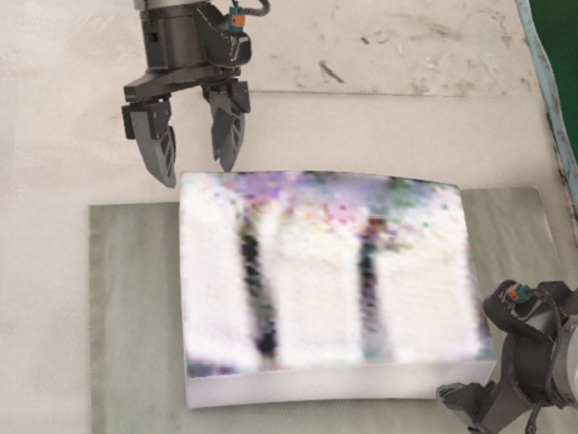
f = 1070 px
which of the point at (410, 408) and the point at (67, 104) does the camera see from farther away
Return JSON. -> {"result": "point at (67, 104)"}
Which is closer to where the photo was taken from, the point at (266, 177) or the point at (566, 82)? Return JSON. -> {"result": "point at (266, 177)"}
Of the two, the point at (260, 45) and the point at (189, 268), which is closest to the camera? Return JSON. -> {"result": "point at (189, 268)"}
Under 2900 mm from the camera, the point at (388, 170)? Return JSON. -> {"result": true}
Distance from the point at (566, 82) to the point at (266, 177)? I need it in mm. Return JSON. -> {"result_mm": 1406}
